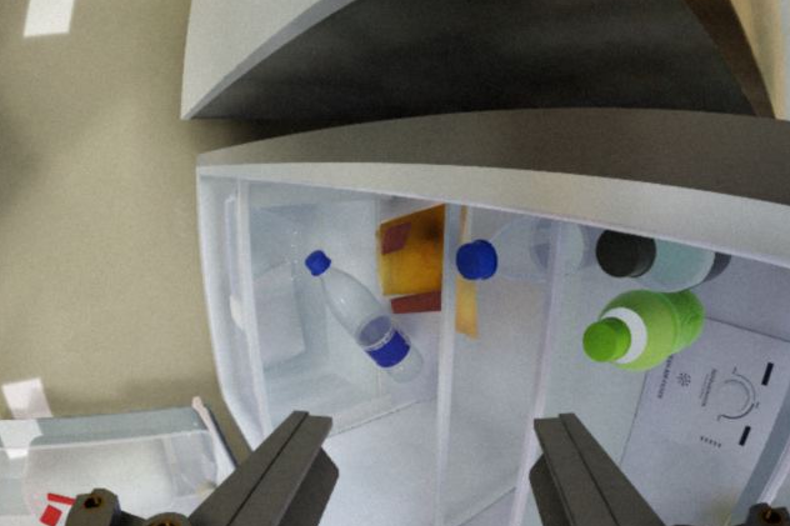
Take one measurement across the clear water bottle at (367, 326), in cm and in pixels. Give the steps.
Actual size ≈ 6.7 cm
Edge pixels: (353, 338), (386, 310)
Apparent size = sqrt((386 - 353)^2 + (338 - 310)^2) = 43 px
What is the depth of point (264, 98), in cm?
49.5
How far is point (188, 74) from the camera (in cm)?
54.6
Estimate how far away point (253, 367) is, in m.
0.587
